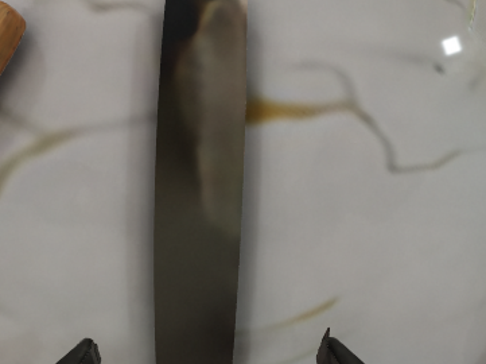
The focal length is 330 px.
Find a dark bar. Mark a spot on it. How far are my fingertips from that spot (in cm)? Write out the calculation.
Where the fingertips would meet: at (208, 356), depth ≈ 9.5 cm
Dark bar: at (220, 30), depth ≈ 12.1 cm
Ahead = object depth − fingertip depth = 12.1 − 9.5 = 2.6 cm
Right of the fingertips ≈ 0.4 cm
Down from the fingertips ≈ -11.6 cm
Total distance = √(ahead² + right² + down²) = √(2.6² + 0.4² + (-11.6)²) = 11.9 cm
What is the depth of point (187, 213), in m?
0.13
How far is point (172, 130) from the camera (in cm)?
12.4
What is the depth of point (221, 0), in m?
0.12
